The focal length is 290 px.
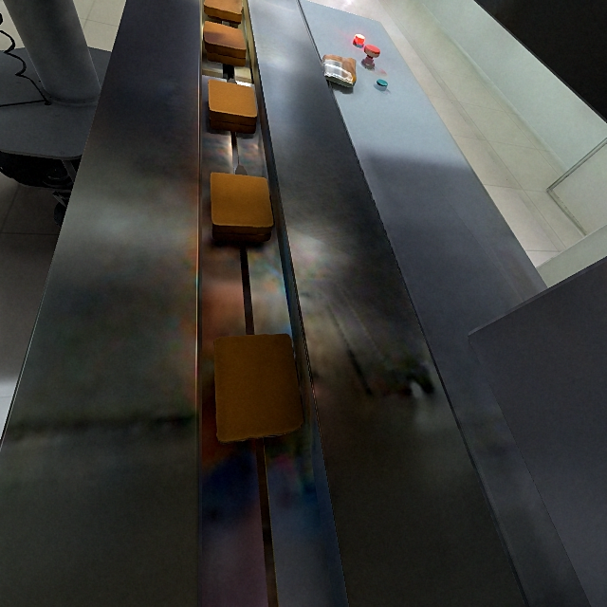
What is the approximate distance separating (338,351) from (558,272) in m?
1.606

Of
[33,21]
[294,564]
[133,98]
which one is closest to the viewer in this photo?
[294,564]

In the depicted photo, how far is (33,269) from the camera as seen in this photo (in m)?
1.020

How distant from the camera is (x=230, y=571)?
20.0 cm

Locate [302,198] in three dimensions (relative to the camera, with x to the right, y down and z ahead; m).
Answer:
(-0.002, -0.125, 0.345)

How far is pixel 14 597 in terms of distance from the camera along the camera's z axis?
0.483 feet

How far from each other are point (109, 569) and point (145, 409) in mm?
85

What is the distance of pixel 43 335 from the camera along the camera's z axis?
20.8cm

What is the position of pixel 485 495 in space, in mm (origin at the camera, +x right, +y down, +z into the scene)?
(167, 177, 265)

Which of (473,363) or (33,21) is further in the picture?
(33,21)

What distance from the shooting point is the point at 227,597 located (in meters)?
0.193

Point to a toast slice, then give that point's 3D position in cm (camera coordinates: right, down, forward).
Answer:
(267, 383), at (-3.0, 6.7, 24.1)

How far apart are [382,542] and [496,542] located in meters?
0.092

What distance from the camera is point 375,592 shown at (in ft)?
0.601

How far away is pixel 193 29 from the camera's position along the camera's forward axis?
48.2 centimetres

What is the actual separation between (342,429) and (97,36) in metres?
2.736

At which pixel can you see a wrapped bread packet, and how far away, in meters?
(340, 68), 0.574 meters

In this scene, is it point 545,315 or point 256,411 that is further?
point 545,315

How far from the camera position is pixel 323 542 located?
0.724 feet
